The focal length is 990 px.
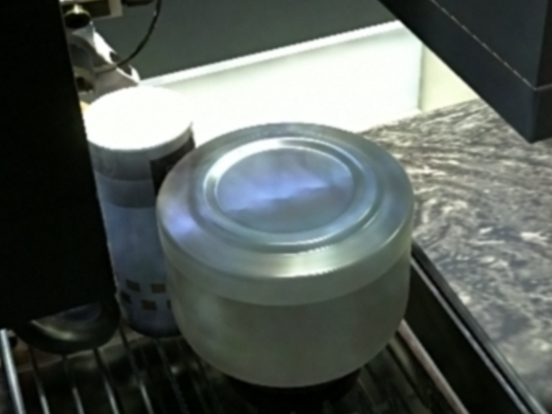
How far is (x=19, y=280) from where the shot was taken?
10.48 inches

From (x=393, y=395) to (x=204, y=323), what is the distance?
0.459 ft

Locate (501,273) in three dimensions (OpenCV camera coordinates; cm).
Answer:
(20.4, 6.0, 89.0)

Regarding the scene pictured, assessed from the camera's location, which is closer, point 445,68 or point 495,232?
point 495,232

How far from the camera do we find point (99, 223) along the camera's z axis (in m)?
0.265

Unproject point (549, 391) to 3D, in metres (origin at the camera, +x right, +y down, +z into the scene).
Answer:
(0.218, 0.147, 0.781)

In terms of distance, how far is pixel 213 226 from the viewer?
59.7cm

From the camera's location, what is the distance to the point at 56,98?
23.9 cm

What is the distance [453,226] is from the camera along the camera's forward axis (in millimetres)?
945

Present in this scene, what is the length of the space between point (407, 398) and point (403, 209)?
16.3 centimetres

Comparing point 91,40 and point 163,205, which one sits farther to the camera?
point 91,40

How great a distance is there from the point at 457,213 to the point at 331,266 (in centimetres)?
41.4

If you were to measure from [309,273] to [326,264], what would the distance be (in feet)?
0.039

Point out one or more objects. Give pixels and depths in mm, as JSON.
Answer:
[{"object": "round container", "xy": [307, 240], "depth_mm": 582}]

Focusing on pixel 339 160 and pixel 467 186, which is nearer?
pixel 339 160

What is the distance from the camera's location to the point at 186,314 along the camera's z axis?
0.629 meters

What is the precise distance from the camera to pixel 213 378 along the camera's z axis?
78.9 cm

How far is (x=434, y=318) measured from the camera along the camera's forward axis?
67.5 centimetres
